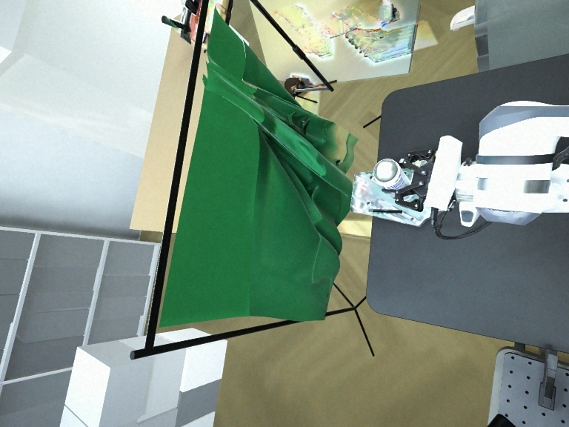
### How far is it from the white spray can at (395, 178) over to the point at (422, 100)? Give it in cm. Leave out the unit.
37.2

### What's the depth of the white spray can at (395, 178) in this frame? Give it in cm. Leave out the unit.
61.1

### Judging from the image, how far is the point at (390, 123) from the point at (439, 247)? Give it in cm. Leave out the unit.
40.7

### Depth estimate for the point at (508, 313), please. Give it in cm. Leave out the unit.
59.3

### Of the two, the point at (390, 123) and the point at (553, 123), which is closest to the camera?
point at (553, 123)

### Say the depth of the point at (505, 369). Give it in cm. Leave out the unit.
57.0

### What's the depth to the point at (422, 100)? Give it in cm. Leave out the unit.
81.0

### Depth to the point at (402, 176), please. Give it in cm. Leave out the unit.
63.2

